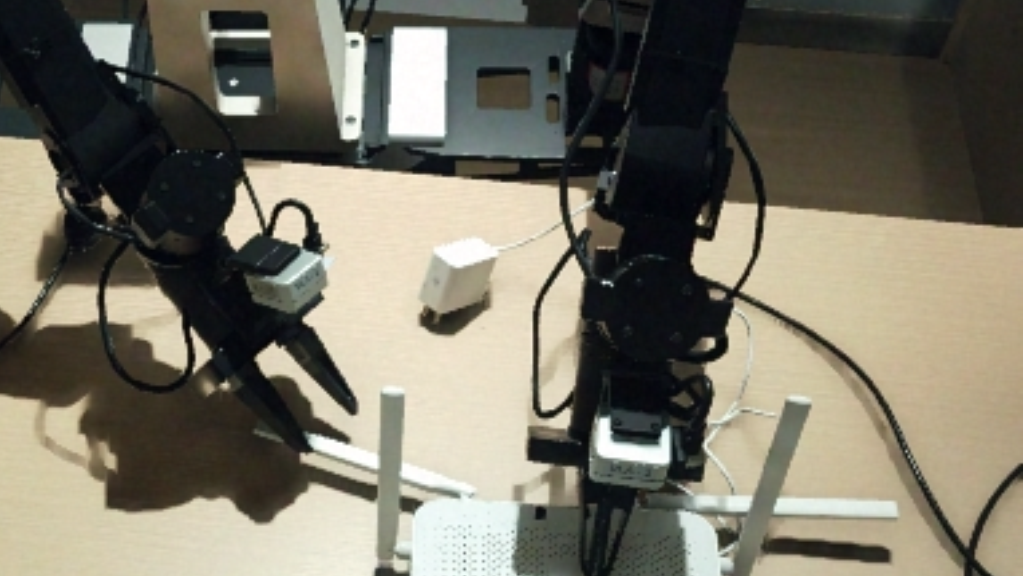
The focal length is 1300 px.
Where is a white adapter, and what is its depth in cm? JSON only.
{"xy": [448, 269], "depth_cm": 97.6}
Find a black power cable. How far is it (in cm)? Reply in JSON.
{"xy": [81, 234], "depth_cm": 105.5}
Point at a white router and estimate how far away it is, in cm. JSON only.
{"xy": [670, 561], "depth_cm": 83.7}
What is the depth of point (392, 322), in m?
1.018
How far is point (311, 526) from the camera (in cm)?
90.2
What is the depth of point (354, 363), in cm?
99.3
